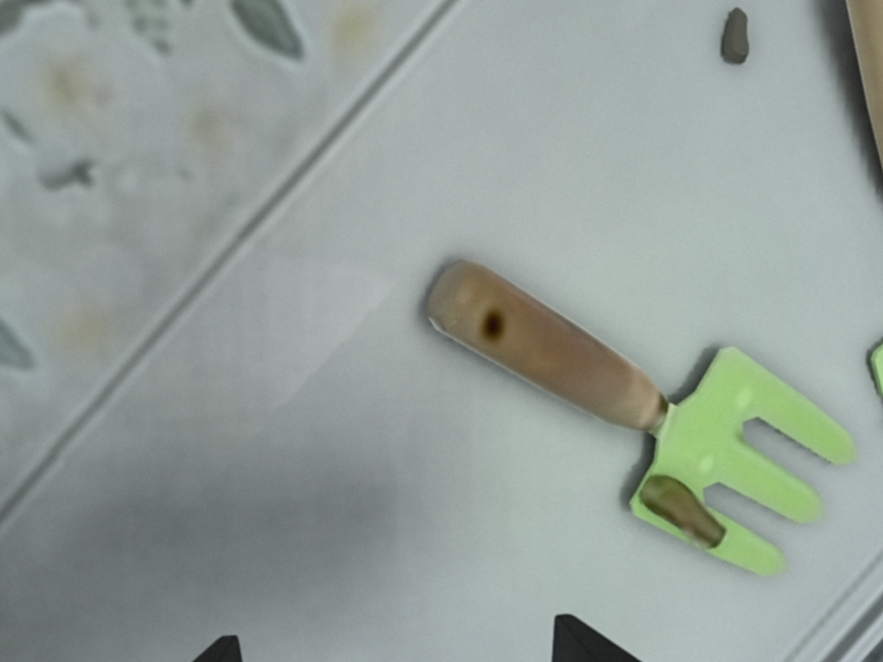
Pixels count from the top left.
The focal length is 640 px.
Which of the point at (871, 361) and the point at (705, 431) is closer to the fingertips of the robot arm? The point at (705, 431) is nearest.
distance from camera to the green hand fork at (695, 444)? The depth is 217 mm.
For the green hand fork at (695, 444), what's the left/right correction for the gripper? That's 105 mm right.
